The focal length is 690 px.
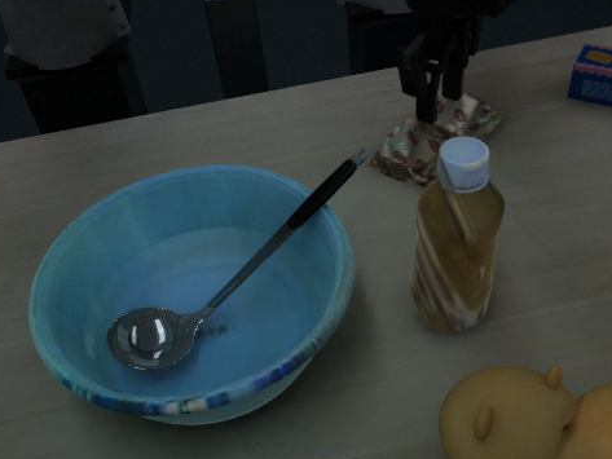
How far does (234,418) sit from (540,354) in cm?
25.8

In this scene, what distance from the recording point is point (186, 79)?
240.1 centimetres

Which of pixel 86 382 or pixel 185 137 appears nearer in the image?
pixel 86 382

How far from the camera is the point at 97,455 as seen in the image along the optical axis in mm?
548

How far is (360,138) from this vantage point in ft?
2.669

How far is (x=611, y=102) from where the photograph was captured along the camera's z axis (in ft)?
2.647

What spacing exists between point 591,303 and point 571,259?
0.178 feet

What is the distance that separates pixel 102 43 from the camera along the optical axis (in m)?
1.002

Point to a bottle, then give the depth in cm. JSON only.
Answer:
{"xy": [456, 247], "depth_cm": 52.3}

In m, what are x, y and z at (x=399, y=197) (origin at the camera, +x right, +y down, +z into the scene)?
(0.099, -0.034, 0.733)

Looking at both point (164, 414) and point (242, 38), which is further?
point (242, 38)

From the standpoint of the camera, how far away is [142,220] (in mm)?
658

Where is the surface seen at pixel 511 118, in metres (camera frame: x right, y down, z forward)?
(0.242, -0.131, 0.814)

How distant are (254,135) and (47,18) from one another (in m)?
0.352

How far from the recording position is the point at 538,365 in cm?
56.7

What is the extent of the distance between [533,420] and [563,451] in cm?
2.5

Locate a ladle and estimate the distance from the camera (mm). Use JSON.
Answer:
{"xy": [294, 223], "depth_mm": 597}

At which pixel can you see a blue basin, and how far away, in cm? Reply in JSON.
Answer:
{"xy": [221, 371], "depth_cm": 55.6}

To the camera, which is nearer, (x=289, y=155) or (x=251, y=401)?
(x=251, y=401)

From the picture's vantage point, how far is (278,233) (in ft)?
1.981
